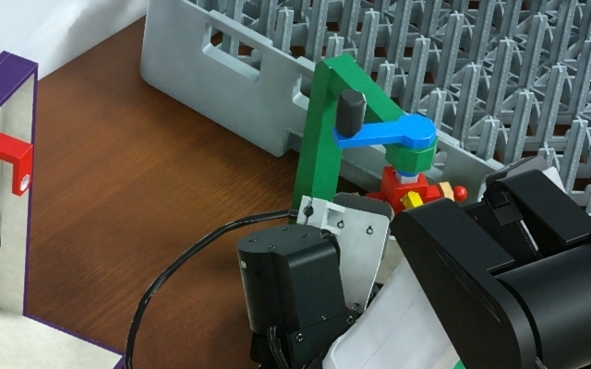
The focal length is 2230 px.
Input: For the spot at pixel column 2, row 330 and the spot at pixel column 519, row 251, whose distance to the camera is larger? Answer in JSON.
Output: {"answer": "spot at pixel column 2, row 330"}
Input: Is the crank at column 354, row 111 nearer to the point the photo was taken from than the spot at pixel column 506, row 199? Answer in JSON.
Output: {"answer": false}
Input: What distance separates the spot at pixel column 325, row 220 from the camera, in meters? Answer in JSON.
Output: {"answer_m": 1.54}
Input: Can you tell how far the spot at pixel column 328, row 100 is from the camera, in meters? Answer in JSON.
Output: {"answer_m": 1.67}
Input: Tell me the distance between the camera and the spot at pixel column 474, row 244. In meters, please. Answer in JSON.
Output: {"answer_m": 1.20}
Input: How far apart are the spot at pixel column 86, row 88 and the crank at column 354, row 111 in real space, point to point, in meters? Answer in JSON.
Output: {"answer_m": 0.45}
